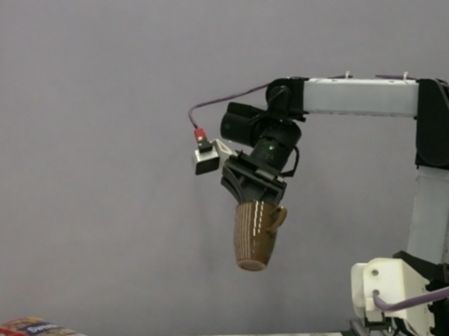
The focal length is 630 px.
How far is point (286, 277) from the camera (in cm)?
126.0
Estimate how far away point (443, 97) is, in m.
0.873
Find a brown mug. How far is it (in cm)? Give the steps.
Pixel: (248, 239)
Edge pixels: (246, 270), (263, 201)
Size in pixels = √((263 - 246)² + (270 - 201)²) = 71 px
True size ≈ 10.0 cm
Distance = focal length × true size / size in pixels = 630 × 10.0 / 71 = 88.7 cm
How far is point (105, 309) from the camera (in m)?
1.227
